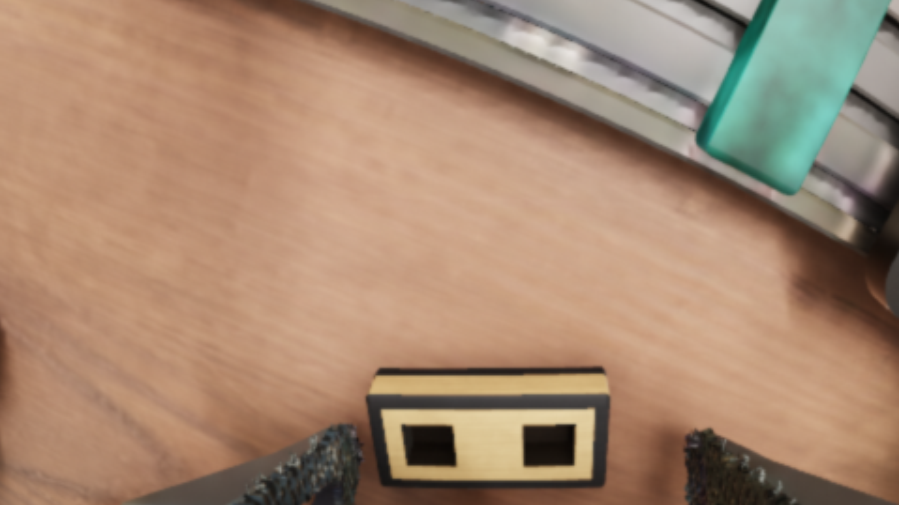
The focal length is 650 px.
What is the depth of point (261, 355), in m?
0.18
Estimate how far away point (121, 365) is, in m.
0.18
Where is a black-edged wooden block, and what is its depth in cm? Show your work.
Position in the image: (408, 421)
Endpoints: (370, 427), (607, 427)
Size in pixels = 607 − 370 = 237 px
Actual size ≈ 6.3 cm
Distance = focal length × actual size / size in pixels = 650 × 6.3 / 237 = 17.3 cm
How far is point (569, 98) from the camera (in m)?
0.13
